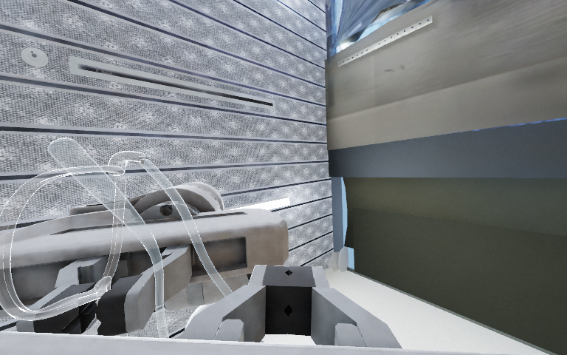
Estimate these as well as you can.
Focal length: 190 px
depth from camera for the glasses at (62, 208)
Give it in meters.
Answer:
0.069 meters.
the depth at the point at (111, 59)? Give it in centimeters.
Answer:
96.5 centimeters.
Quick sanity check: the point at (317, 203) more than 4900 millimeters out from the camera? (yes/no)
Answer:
No.
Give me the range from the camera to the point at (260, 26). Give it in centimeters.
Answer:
153.3 centimeters.
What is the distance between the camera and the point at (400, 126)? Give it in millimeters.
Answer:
1545 millimeters.
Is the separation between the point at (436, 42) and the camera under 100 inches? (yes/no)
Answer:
Yes.
